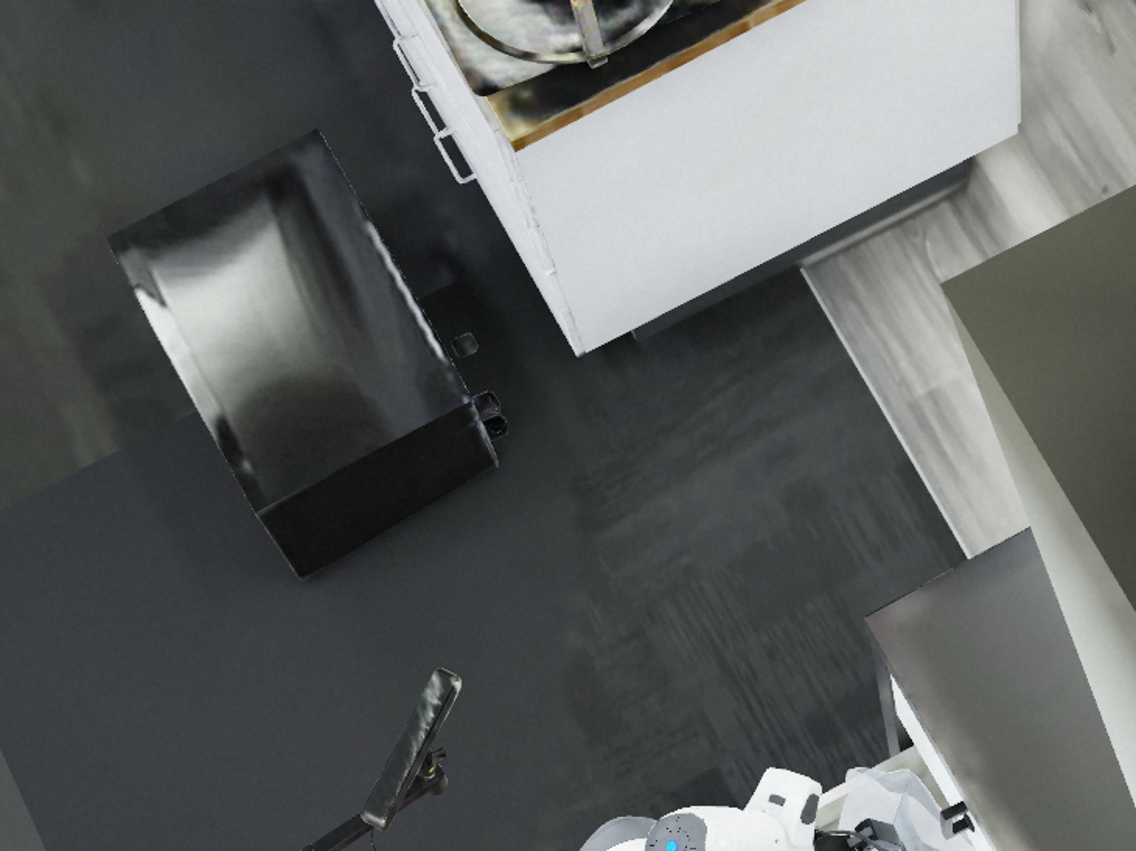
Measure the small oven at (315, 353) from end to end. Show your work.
Actual size ≈ 60.3 cm
Endpoints: (214, 181), (410, 515)
Apparent size = √((410 − 214)² + (515 − 181)²) = 387 px
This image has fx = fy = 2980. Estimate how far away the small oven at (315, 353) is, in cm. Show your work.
Depth = focal length × actual size / apparent size = 2980 × 60.3 / 387 = 464.3 cm
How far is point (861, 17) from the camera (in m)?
4.28
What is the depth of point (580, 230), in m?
4.43
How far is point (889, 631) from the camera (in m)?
2.97
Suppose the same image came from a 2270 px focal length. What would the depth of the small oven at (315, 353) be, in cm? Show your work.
Depth = focal length × actual size / apparent size = 2270 × 60.3 / 387 = 353.7 cm
